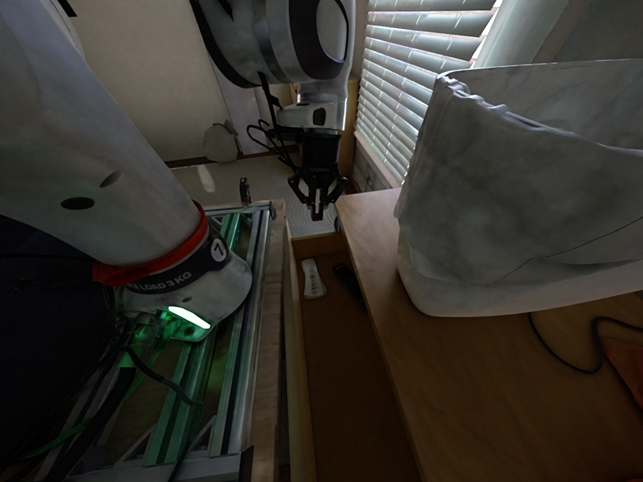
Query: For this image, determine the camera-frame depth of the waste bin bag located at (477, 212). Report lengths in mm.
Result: roughly 123mm
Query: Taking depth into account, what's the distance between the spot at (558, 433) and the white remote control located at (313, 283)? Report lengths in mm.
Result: roughly 476mm
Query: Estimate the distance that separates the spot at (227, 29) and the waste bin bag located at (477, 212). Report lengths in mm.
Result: roughly 332mm
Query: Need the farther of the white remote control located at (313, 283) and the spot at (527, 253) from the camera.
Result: the white remote control located at (313, 283)
